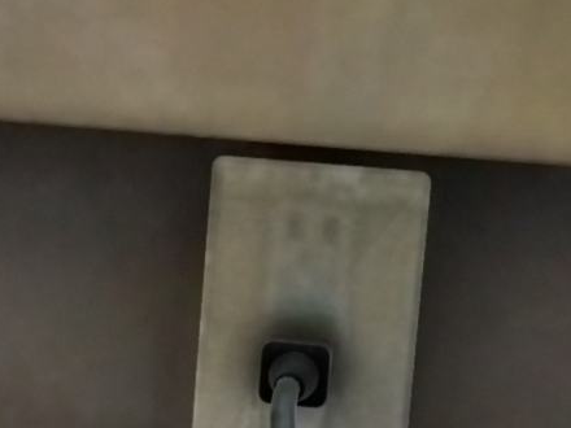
**Question:** I need to know: is pixel column 14, row 213 over 37 centimeters from the camera? Reply YES or NO.
**Answer:** YES.

**Question:** how far away is pixel column 534, row 13 from pixel column 186, row 23
In cm, please.
**Answer:** About 12.0 centimeters.

**Question:** How far away from the viewer does pixel column 422, row 354 sit (cm)?
**Answer:** About 53.2 centimeters.

**Question:** Length of the straight line joining pixel column 223, row 380 and pixel column 14, row 213 (cm)?
**Answer:** About 10.0 centimeters.

**Question:** How far back from the lens is pixel column 338, row 125 (cm)?
**Answer:** About 51.3 centimeters.

**Question:** For this image, determine the depth of pixel column 186, row 23. In cm, please.
**Answer:** About 51.4 centimeters.

**Question:** Say how far pixel column 422, row 354 is from pixel column 348, row 378. In cm, please.
**Answer:** About 2.9 centimeters.

